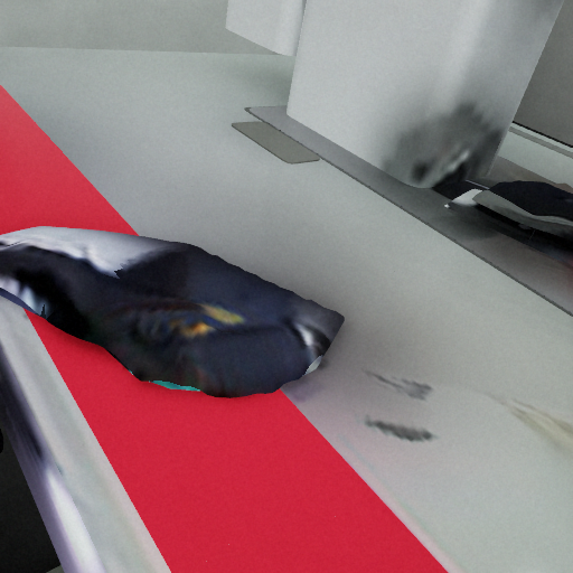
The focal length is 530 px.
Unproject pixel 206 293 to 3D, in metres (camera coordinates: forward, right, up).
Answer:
(0.205, -0.031, -0.003)

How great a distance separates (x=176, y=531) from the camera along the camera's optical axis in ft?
0.447

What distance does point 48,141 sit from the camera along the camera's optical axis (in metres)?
0.315

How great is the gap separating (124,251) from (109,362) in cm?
5.4

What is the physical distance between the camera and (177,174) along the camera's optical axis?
311 millimetres

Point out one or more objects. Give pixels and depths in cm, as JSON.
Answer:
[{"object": "navy fabric scrap", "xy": [191, 334], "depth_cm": 18.4}]

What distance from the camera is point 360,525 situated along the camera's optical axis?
14.7cm

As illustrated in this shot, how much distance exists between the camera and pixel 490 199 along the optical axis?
32.8 cm

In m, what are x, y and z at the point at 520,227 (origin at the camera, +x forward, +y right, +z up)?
(0.336, 0.150, 0.038)

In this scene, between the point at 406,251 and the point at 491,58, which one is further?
the point at 491,58

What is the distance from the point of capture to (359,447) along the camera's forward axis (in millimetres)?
170

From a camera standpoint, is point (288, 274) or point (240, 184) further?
point (240, 184)

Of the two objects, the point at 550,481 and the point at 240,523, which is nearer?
the point at 240,523

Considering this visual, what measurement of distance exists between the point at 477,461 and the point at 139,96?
0.363m

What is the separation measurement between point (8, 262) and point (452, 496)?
0.176 metres

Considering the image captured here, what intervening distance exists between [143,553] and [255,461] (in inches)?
1.59

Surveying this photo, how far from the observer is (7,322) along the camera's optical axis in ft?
0.611

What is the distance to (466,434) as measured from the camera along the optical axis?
18.3 centimetres
